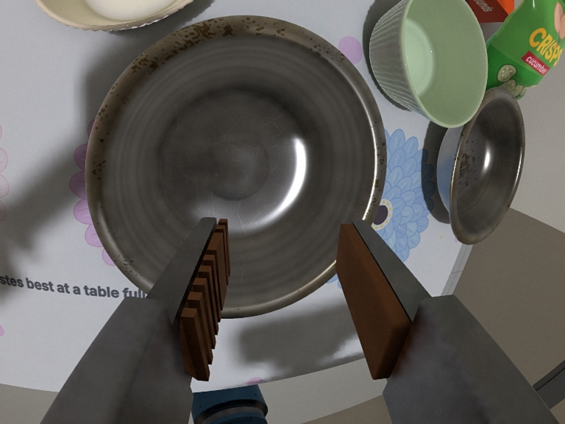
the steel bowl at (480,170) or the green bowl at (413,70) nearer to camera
the green bowl
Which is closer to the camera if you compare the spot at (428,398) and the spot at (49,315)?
the spot at (428,398)
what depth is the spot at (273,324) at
28.2 centimetres
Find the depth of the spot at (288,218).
22.6 centimetres
